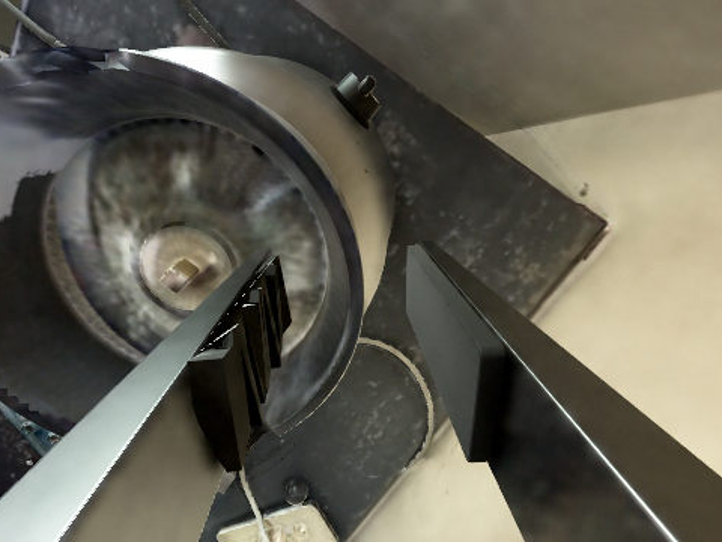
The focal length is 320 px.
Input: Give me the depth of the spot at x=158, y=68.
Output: 6.4 cm
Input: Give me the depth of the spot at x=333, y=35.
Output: 21.5 cm
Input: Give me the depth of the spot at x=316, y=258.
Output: 11.1 cm
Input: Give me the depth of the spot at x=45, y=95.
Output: 7.0 cm
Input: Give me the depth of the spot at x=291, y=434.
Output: 32.9 cm
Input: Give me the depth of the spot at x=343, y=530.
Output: 37.3 cm
